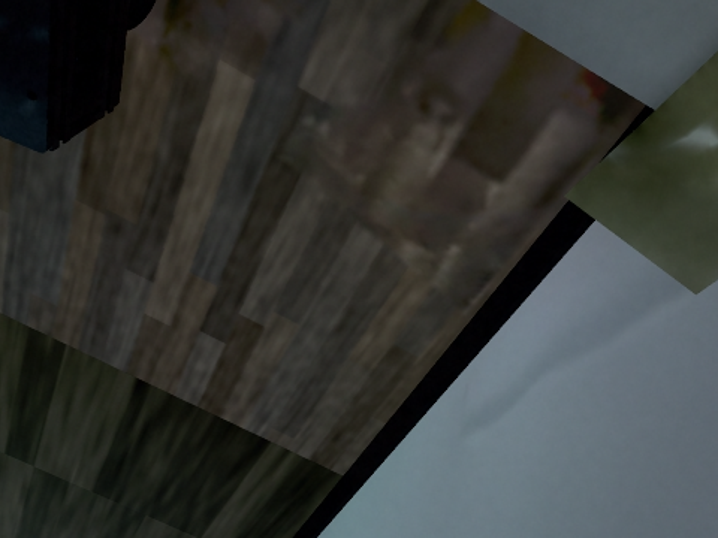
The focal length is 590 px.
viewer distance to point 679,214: 12 centimeters
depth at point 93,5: 60 centimeters
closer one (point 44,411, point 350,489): point 350,489
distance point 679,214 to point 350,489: 137 centimeters
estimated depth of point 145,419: 154 centimeters
